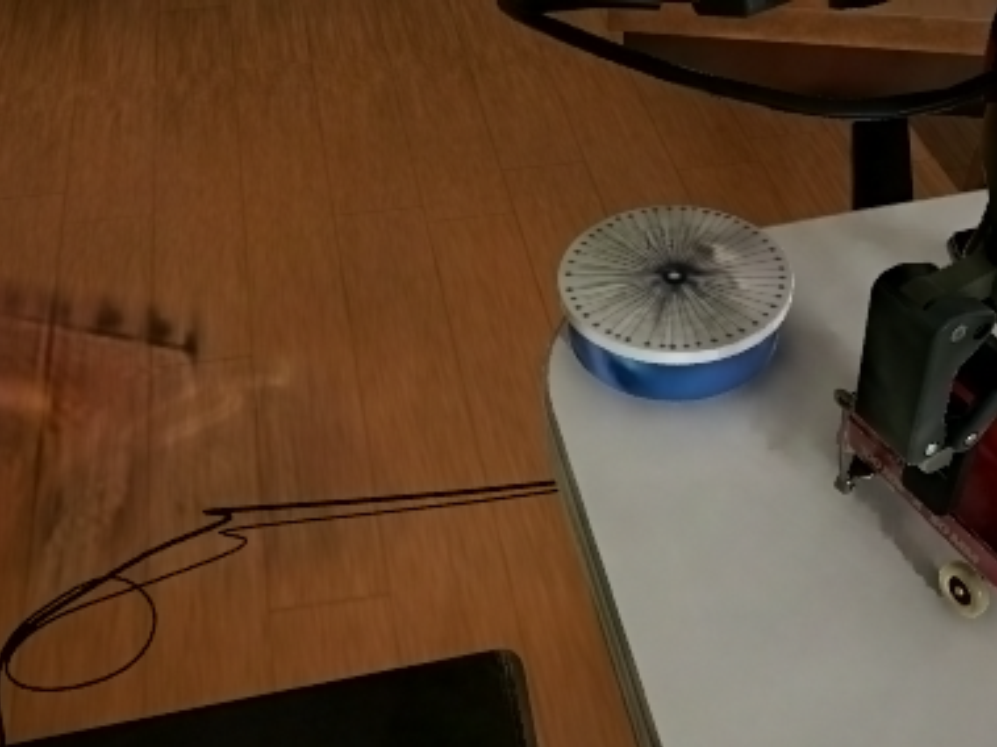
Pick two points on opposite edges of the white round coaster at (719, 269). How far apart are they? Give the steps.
Real size ≈ 10.2 cm
Opposite edges: (557, 285), (793, 285)
Size in the image = 793 − 557 = 236 px
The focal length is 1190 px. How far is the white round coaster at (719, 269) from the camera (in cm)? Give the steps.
Depth = focal length × real size / size in the image = 1190 × 10.2 / 236 = 51.4 cm
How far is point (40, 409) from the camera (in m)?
1.542
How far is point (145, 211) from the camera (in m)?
1.820
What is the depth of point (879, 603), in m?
0.442
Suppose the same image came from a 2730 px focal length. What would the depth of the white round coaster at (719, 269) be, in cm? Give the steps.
Depth = focal length × real size / size in the image = 2730 × 10.2 / 236 = 118.0 cm
